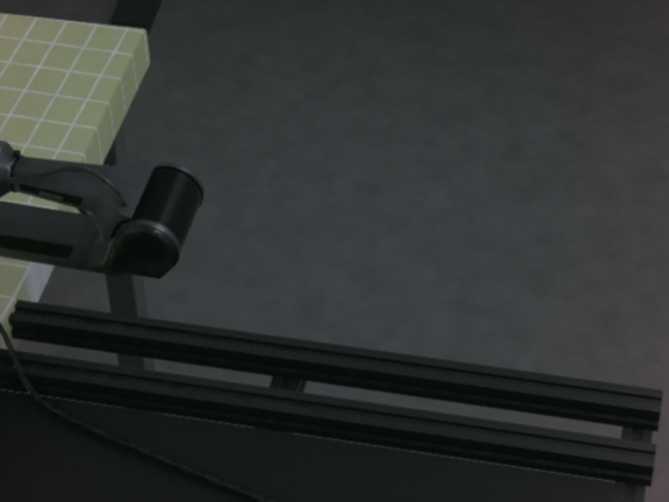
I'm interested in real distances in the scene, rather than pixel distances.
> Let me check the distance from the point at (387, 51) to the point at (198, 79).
Around 0.36 m, point to point.
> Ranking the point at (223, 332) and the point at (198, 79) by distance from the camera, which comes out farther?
The point at (198, 79), I'd say.
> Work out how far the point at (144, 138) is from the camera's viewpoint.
The point at (144, 138) sits about 3.36 m away.
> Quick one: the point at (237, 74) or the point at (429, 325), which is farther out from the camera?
Looks like the point at (237, 74).
